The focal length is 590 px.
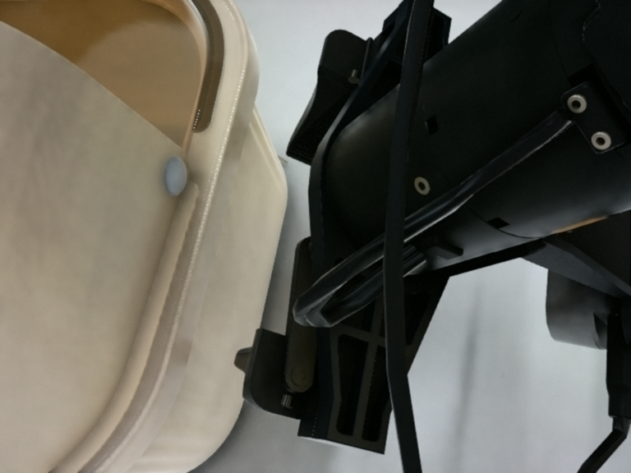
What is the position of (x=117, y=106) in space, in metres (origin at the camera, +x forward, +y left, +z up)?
(0.194, 0.065, 0.043)

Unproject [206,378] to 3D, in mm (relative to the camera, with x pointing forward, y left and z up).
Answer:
(273, 51, -66)

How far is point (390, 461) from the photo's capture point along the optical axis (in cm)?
30.9

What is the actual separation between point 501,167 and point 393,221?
0.03 meters

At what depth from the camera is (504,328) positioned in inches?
12.68

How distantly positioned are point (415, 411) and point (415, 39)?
0.26 meters

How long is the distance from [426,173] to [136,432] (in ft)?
0.44

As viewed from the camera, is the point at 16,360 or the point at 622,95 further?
the point at 16,360

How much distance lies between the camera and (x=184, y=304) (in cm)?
21.6

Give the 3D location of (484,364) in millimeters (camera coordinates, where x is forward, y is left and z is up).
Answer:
(317, -91, -69)

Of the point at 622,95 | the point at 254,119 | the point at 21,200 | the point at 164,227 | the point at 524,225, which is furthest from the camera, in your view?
the point at 254,119

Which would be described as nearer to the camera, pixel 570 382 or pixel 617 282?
pixel 617 282

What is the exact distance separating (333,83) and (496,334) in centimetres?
17.1

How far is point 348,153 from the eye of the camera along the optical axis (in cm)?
17.5

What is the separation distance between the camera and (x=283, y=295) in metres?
0.36

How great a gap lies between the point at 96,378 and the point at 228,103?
12.2 centimetres

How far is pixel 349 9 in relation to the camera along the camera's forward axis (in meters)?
0.43

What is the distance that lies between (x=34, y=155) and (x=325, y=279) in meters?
0.10

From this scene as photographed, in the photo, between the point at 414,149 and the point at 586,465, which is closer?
the point at 414,149

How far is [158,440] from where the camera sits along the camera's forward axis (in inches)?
9.85

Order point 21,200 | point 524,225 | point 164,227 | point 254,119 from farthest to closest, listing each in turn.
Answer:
1. point 254,119
2. point 164,227
3. point 21,200
4. point 524,225

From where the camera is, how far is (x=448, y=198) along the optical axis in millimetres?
117

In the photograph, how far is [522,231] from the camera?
0.14 m
